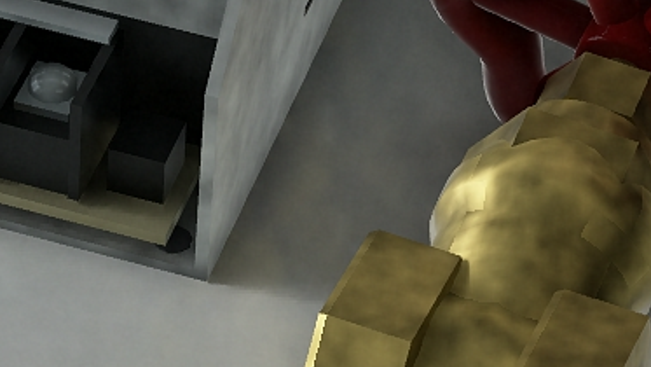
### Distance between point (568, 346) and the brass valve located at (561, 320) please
4 mm

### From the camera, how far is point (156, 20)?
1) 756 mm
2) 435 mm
2

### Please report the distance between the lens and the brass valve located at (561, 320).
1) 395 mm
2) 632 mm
1

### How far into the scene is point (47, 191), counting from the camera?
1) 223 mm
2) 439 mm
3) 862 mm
2

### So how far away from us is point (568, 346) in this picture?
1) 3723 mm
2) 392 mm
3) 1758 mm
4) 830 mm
2

